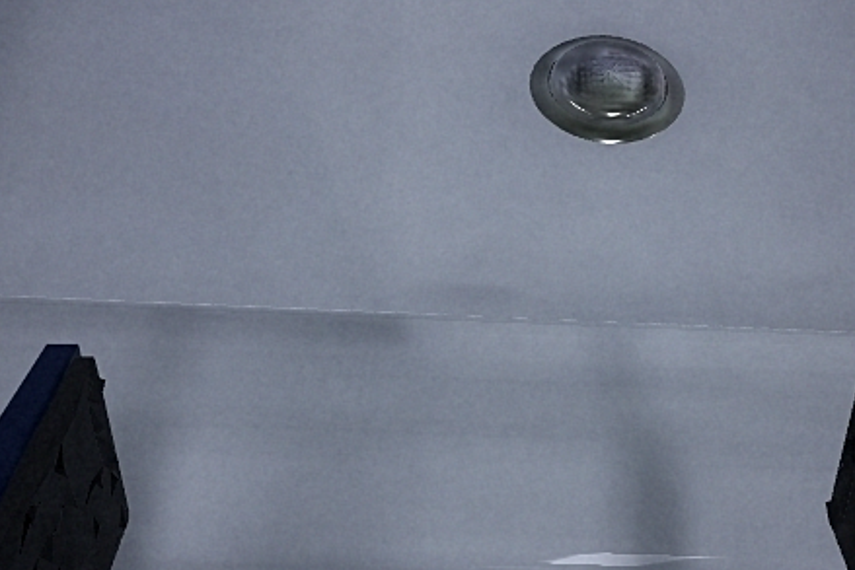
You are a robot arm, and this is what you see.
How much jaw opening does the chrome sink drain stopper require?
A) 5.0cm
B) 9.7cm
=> A) 5.0cm
